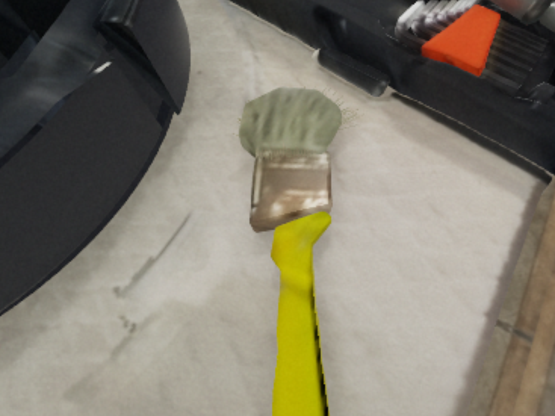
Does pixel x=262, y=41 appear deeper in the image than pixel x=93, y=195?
yes
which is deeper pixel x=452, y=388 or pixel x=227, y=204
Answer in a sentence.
My answer is pixel x=227, y=204.
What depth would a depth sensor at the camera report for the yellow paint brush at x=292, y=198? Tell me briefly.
Around 0.142 m.
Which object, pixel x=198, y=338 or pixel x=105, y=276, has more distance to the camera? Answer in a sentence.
Pixel x=105, y=276 is deeper.
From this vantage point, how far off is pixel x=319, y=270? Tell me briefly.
Around 0.140 m.
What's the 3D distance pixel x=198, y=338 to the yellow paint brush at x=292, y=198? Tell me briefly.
~0.074 m
